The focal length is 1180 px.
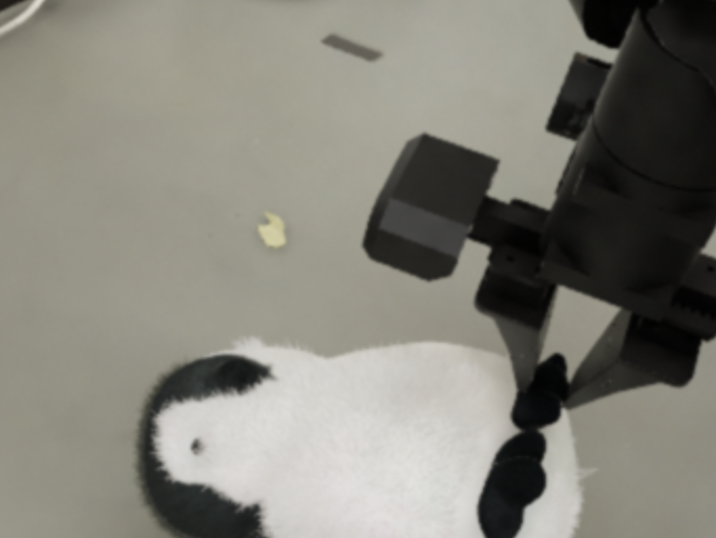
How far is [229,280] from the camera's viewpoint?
33.82 inches

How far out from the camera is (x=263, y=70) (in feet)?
3.70

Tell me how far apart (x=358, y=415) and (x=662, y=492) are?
27.0 cm

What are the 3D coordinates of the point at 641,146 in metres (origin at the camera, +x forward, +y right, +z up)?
(0.414, 0.094, 0.041)

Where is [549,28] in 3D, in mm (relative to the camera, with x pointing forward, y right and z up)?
(1228, 188, 239)

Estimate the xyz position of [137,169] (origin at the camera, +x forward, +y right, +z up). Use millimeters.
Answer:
(974, -183, 83)

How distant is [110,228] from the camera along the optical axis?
0.90 metres

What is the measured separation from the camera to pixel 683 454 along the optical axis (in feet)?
2.45

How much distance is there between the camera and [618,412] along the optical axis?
773mm

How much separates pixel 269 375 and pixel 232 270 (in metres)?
0.30

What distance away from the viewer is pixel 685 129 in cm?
40.2

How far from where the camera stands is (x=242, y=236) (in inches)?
35.63

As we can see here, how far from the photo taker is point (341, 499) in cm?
50.8

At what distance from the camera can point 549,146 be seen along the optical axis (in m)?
1.04

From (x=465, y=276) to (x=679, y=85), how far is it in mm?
493
